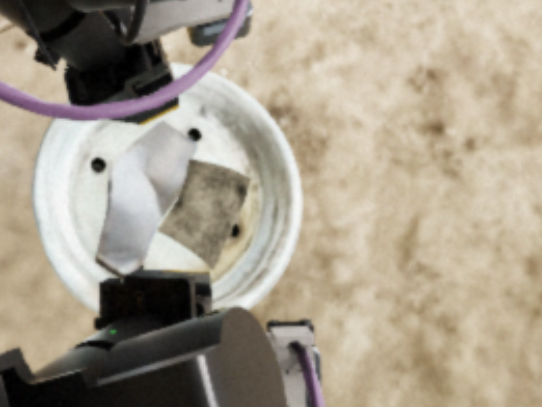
Question: I'm checking: the spot at pixel (x=196, y=216) further than 0.71 m from the camera?
Answer: No

Question: Which is closer to the camera if you compare the spot at pixel (x=225, y=216) and the spot at pixel (x=75, y=260)?
Answer: It looks like the spot at pixel (x=75, y=260) is nearer.

Question: What distance separates the spot at pixel (x=160, y=148) from the camera, in m?
Answer: The spot at pixel (x=160, y=148) sits about 0.477 m away.

Question: Now find how far the spot at pixel (x=210, y=28) is from the spot at pixel (x=196, y=216). Use m.
Answer: Close to 0.149 m.

